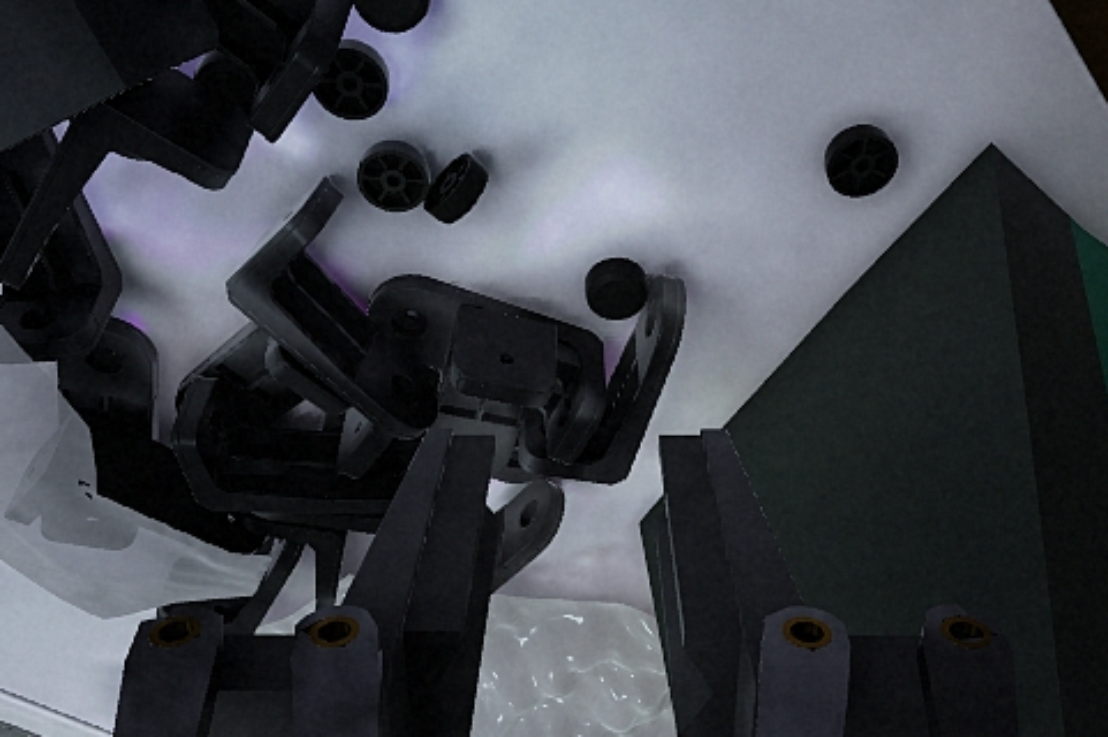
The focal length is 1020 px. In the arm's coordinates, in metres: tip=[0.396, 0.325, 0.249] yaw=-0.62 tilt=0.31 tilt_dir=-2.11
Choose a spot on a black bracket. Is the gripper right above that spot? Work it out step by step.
Black bracket: pixel (171, 137)
Spot straight below the gripper: (566, 58)
Error right in the picture ≈ -0.108 m
Error up in the picture ≈ -0.001 m
Picture right, in the arm's axes = (cos(yaw), sin(yaw)) = (cos(-0.62), sin(-0.62)) = (0.814, -0.581)
Picture up, in the arm's axes = (-sin(yaw), cos(yaw)) = (0.581, 0.814)
Move = error right × picture right + error up × picture up = -0.108 × (0.814, -0.581) + (-0.001) × (0.581, 0.814) = (-0.088, 0.062) m
Goal = tip + move = (0.396, 0.325) + (-0.088, 0.062) = (0.308, 0.387) m
Length of the move = √((-0.088)² + 0.062²) = 0.108 m
Lined up (within 0.02 m)? 0.108 ≥ 0.02, so no
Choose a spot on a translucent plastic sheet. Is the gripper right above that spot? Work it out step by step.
Translucent plastic sheet: pixel (58, 530)
Spot straight below the gripper: (566, 58)
Error right in the picture ≈ -0.194 m
Error up in the picture ≈ -0.160 m
Picture right, in the arm's axes = (cos(yaw), sin(yaw)) = (cos(-0.62), sin(-0.62)) = (0.814, -0.581)
Picture up, in the arm's axes = (-sin(yaw), cos(yaw)) = (0.581, 0.814)
Move = error right × picture right + error up × picture up = -0.194 × (0.814, -0.581) + (-0.160) × (0.581, 0.814) = (-0.251, -0.018) m
Goal = tip + move = (0.396, 0.325) + (-0.251, -0.018) = (0.145, 0.307) m
Length of the move = √((-0.251)² + (-0.018)²) = 0.252 m
Lined up (within 0.02 m)? 0.252 ≥ 0.02, so no
